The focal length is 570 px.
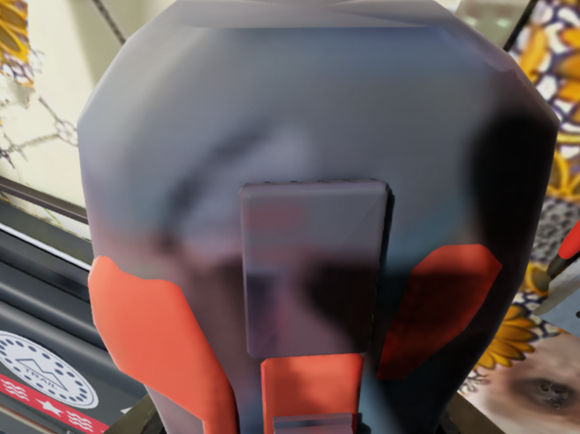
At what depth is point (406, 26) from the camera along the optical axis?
0.151 feet

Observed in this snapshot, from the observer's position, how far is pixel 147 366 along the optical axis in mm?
59

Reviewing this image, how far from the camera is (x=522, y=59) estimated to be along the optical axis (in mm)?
167

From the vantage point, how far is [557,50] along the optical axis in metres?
0.162

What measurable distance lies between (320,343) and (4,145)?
0.289 metres

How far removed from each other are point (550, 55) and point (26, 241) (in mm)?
273

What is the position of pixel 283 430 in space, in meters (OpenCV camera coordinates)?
(-0.001, 0.024, 0.064)

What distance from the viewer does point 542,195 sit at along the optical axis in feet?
0.176

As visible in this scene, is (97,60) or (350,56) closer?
(350,56)

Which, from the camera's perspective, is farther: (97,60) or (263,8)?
(97,60)

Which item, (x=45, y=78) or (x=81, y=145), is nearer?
(x=81, y=145)

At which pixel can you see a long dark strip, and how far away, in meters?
[19,192], 0.314 meters

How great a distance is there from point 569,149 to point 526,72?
0.031m

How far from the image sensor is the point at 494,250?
0.181 feet

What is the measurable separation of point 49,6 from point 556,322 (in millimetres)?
226

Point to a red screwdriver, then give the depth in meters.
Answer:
[570, 247], 0.196 meters

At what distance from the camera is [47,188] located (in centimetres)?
31.2

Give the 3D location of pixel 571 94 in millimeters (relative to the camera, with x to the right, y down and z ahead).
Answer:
(83, -36, 169)

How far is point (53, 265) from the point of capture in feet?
1.029
